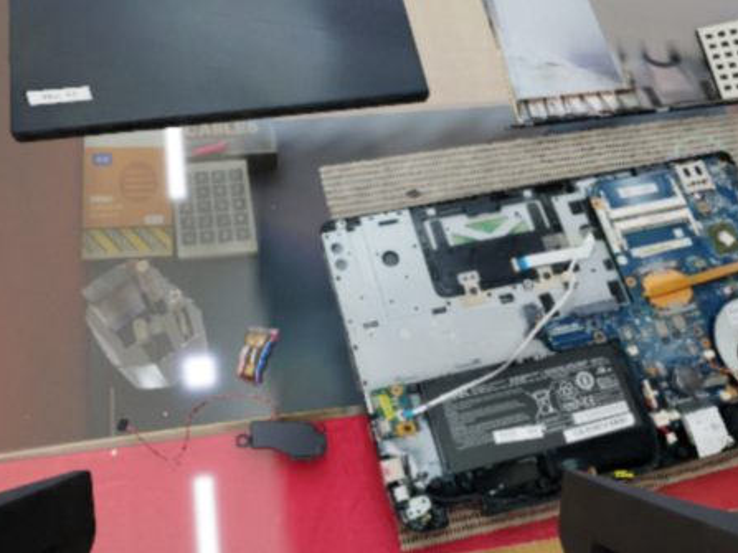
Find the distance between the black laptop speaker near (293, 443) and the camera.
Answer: Its depth is about 46.2 cm.
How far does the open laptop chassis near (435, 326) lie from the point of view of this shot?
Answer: Around 51.0 cm.
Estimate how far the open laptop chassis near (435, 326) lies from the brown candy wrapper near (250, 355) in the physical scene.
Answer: I'd say 14.4 cm.
